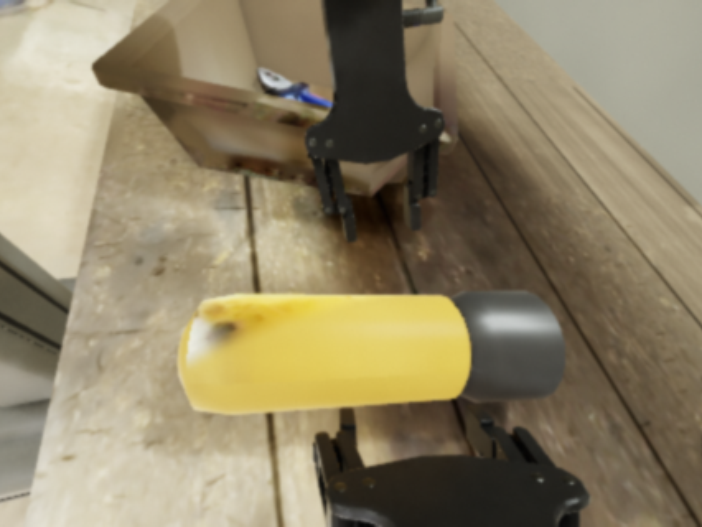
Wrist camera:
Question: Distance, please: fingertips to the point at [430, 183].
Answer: 15.3cm

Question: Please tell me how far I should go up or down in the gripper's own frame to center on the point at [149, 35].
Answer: Up 31.2cm

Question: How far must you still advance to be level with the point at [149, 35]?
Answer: 14.9cm

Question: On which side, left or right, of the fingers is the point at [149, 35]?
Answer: Left

